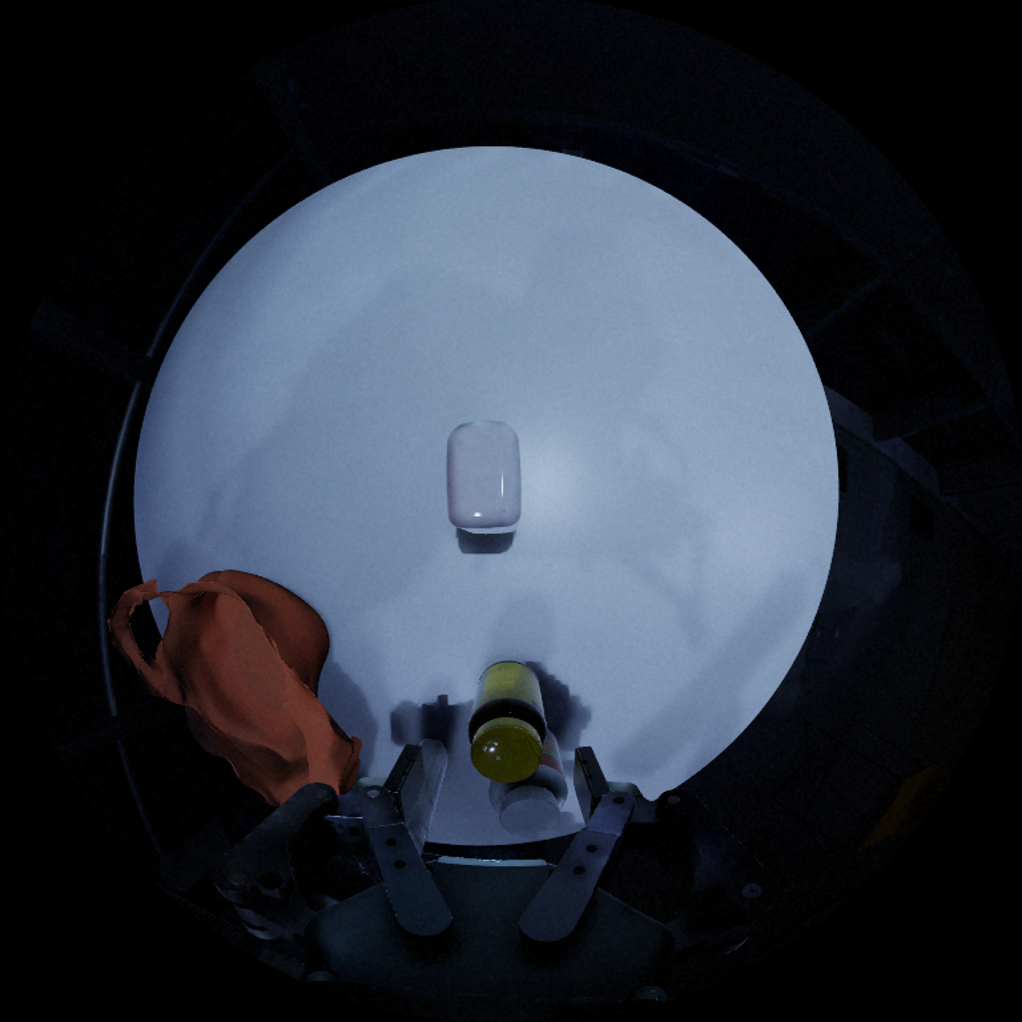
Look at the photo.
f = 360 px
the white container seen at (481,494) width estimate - 4.1 centimeters
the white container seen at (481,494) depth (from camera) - 18.6 centimeters
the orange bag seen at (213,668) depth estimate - 24.9 centimeters
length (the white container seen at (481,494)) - 6.9 centimeters
